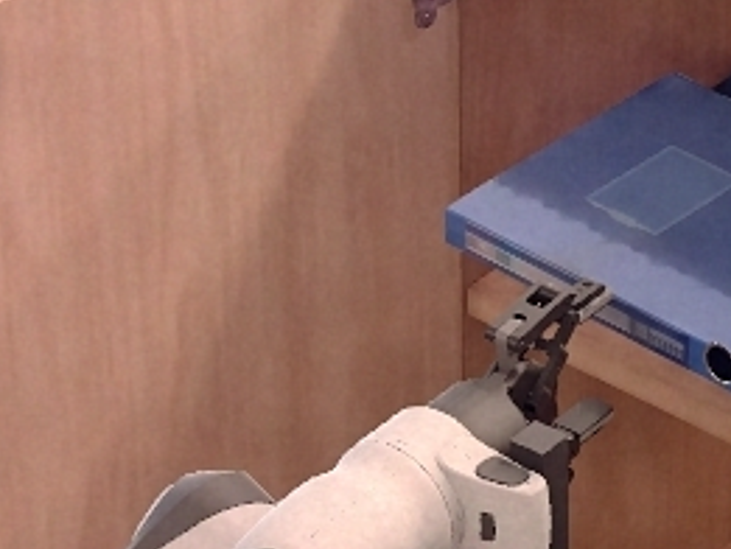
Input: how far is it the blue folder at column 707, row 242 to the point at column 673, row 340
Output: They're about 0.10 m apart.
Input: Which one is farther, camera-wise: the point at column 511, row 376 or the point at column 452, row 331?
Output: The point at column 452, row 331 is further away.
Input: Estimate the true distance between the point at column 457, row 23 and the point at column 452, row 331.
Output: They're about 0.26 m apart.
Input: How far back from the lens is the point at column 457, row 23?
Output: It's 3.22 m away.
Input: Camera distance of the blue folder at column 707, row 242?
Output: Maybe 3.00 m.
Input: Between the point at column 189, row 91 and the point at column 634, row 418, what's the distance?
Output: It comes to 0.66 m.
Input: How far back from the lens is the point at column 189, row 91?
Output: 3.09 m.
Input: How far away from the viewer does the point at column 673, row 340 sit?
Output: 2.92 m from the camera.
